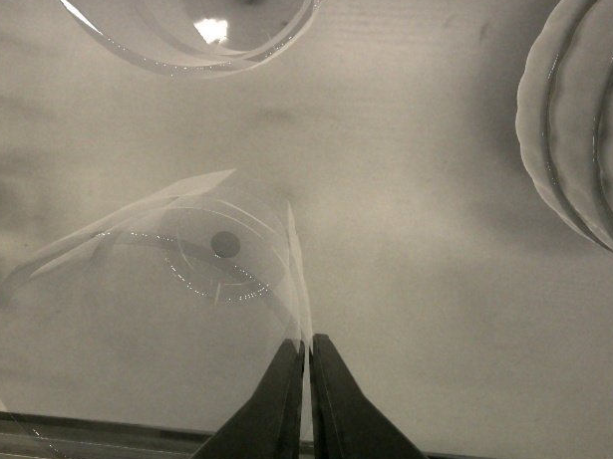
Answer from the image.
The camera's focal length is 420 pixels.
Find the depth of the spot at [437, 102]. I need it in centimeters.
20.1
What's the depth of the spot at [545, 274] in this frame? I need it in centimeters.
22.6
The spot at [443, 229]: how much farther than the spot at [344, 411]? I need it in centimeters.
15.1
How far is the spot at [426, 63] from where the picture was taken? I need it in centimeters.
19.6
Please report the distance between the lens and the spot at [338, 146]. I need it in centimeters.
21.0
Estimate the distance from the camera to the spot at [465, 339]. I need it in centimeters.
24.0
